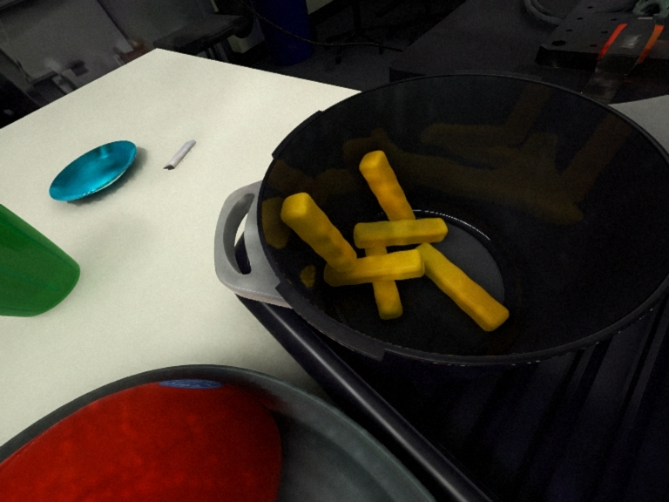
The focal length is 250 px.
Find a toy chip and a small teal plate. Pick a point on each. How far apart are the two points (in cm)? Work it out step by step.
Toy chip: pixel (410, 234), depth ~ 14.0 cm
Small teal plate: pixel (105, 159), depth ~ 29.7 cm
Gap across the image ~ 32.7 cm
Depth gap = 29.7 - 14.0 = 15.7 cm
Total distance = sqrt(gap across the image**2 + depth gap**2) = sqrt(32.7**2 + 15.7**2) = 36.3 cm
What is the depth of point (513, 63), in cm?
24.4
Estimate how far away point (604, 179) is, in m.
0.080
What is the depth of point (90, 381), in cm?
15.3
